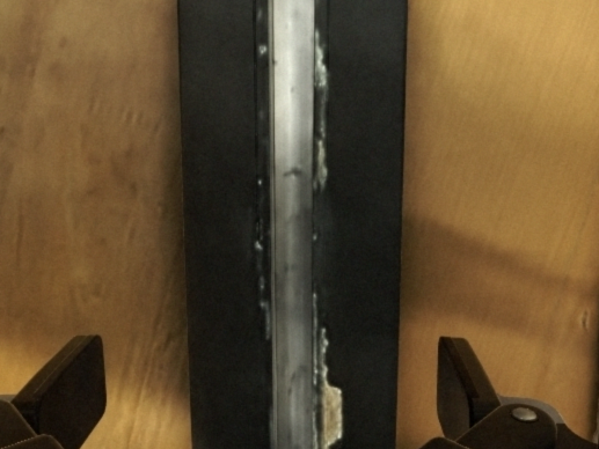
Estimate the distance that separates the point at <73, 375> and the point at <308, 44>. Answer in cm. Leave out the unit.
11.7
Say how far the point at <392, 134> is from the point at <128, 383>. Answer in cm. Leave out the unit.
13.0
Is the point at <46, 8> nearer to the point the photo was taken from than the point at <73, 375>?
no
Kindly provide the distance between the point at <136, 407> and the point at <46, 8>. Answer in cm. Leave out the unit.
14.0
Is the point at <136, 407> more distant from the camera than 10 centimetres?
yes
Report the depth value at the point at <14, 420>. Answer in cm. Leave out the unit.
12.2
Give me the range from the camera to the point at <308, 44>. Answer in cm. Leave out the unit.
20.1
